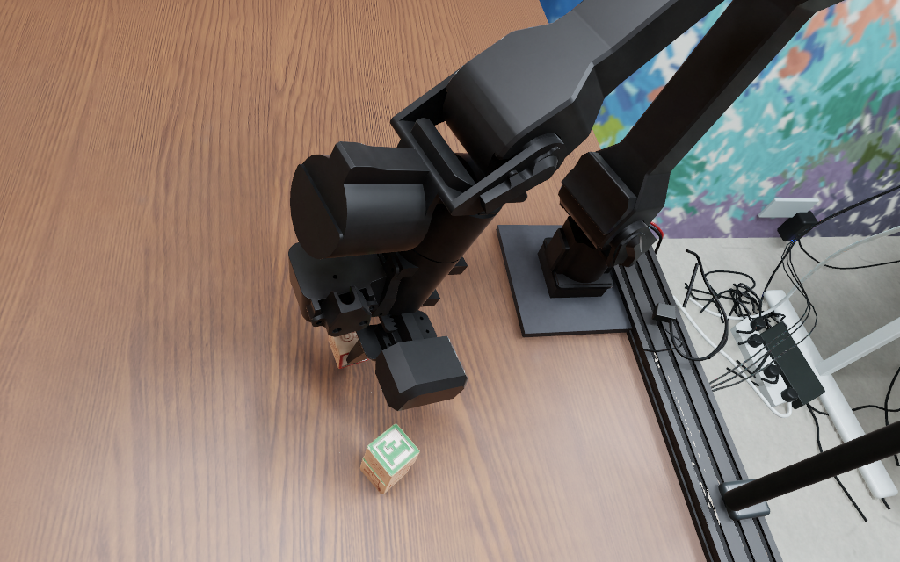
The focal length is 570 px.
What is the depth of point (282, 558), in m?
0.43
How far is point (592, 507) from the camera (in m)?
0.50
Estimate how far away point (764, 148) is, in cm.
145.9
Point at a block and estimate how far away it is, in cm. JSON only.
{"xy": [389, 464], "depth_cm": 42.9}
